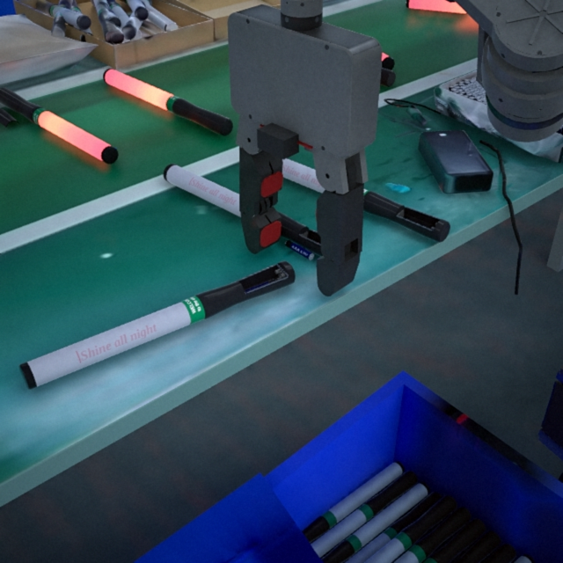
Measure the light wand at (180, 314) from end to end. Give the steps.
Physical span: about 33.0 cm
Edges: (22, 378), (293, 269)
Span in pixels = sqrt((293 - 22)^2 + (378 - 269)^2) = 292 px
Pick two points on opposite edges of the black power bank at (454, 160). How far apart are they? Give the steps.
Physical span: about 8.2 cm
Edges: (432, 174), (477, 148)
Span in pixels = sqrt((477 - 432)^2 + (174 - 148)^2) = 52 px
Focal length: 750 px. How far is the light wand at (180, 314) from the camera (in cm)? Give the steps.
Distance from the camera = focal length * physical span / span in pixels = 750 * 33.0 / 292 = 84.8 cm
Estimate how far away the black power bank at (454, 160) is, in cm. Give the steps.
Distance from the camera = focal length * physical span / span in pixels = 750 * 8.2 / 52 = 118.3 cm
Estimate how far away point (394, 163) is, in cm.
115.9
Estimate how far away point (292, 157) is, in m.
1.17
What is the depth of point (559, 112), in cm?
64.0
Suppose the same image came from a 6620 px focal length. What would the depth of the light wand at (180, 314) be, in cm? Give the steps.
Distance from the camera = focal length * physical span / span in pixels = 6620 * 33.0 / 292 = 748.2 cm
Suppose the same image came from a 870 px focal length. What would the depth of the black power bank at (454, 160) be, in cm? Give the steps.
Distance from the camera = focal length * physical span / span in pixels = 870 * 8.2 / 52 = 137.2 cm
